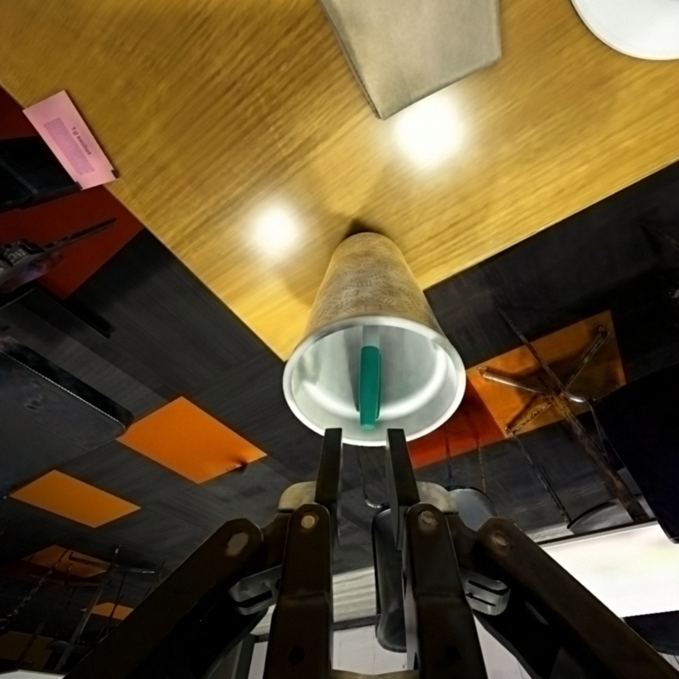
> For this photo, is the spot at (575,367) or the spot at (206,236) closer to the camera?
spot at (206,236)
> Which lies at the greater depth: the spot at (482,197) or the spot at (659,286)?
spot at (659,286)
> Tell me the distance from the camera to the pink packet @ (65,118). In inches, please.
8
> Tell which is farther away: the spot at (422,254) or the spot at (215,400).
spot at (215,400)
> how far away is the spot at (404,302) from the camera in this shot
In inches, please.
6
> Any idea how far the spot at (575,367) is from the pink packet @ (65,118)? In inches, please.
64
